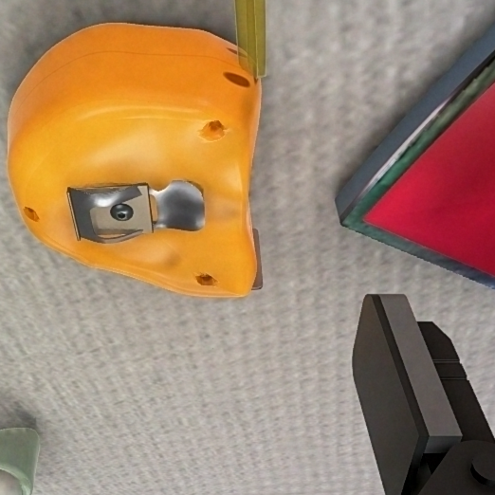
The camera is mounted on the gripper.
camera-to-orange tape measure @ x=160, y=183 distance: 185 mm
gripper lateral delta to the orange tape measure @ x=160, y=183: 3 mm right
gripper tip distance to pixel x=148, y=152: 43 mm
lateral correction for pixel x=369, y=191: right
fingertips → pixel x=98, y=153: 44 mm
